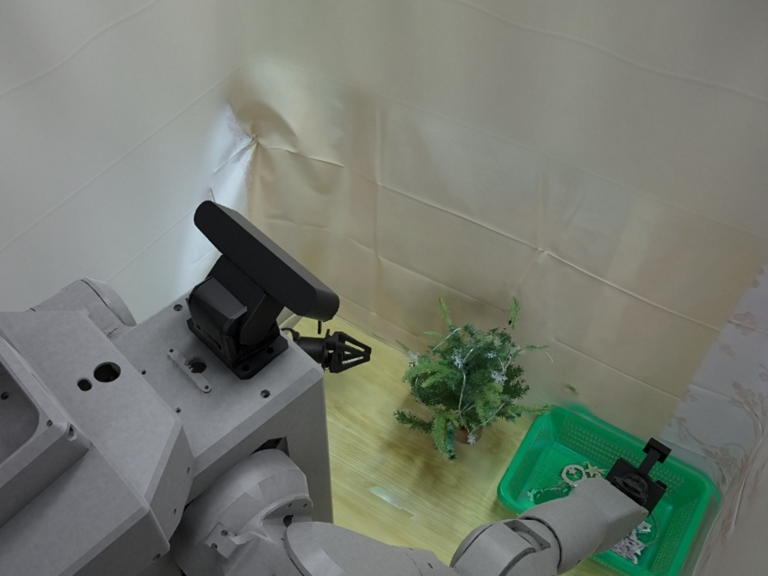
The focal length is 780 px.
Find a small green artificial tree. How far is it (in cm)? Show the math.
Pixel: (487, 402)
Endpoints: (446, 461), (504, 331)
Span in the image = sqrt((504 - 446)**2 + (461 - 331)**2) = 142 px
Real span ~ 27.9 cm
Distance = focal length * real span / span in the image = 780 * 27.9 / 142 = 153.3 cm
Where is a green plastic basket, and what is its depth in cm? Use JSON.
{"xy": [546, 440], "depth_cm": 168.0}
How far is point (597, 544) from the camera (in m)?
1.228
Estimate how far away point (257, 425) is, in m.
0.744
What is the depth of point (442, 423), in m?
1.508
